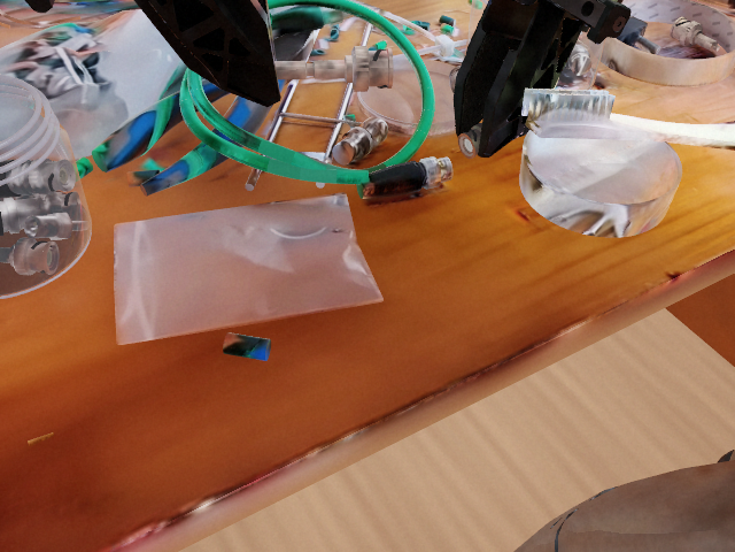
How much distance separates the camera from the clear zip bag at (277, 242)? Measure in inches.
13.0 inches

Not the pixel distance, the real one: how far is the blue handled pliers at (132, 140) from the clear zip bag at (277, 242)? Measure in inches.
3.6 inches

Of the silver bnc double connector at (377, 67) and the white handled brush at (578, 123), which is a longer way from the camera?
the white handled brush

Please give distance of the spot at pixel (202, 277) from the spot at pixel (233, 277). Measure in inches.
0.5 inches

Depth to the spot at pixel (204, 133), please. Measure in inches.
14.0 inches

